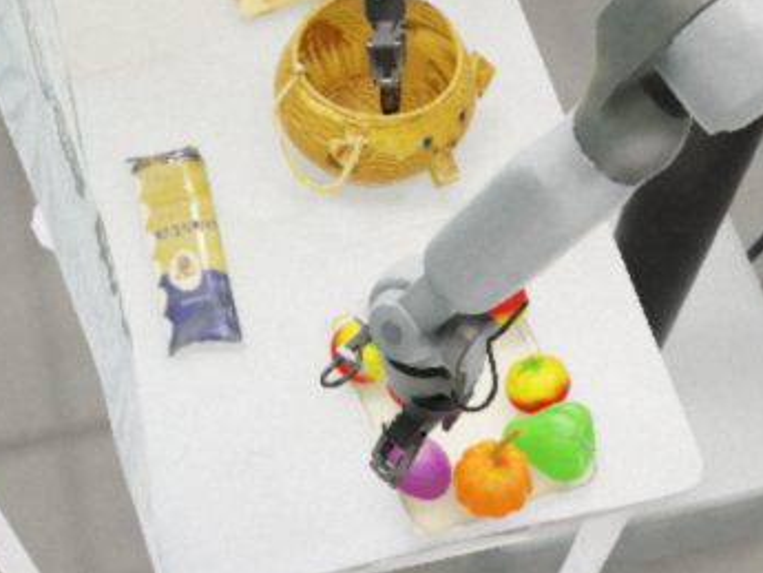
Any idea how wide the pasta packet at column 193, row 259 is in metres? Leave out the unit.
0.08
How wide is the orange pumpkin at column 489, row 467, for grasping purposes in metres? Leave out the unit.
0.08
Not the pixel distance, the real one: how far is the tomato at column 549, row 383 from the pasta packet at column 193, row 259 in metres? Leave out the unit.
0.44
